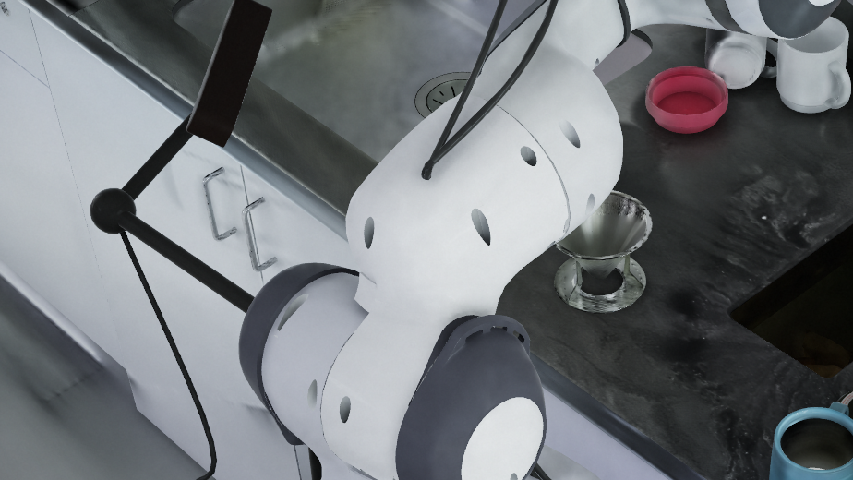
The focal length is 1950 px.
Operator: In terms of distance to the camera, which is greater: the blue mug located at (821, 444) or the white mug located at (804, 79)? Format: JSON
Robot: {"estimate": "white mug"}
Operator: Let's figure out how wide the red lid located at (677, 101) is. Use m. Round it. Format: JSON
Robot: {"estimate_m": 0.1}
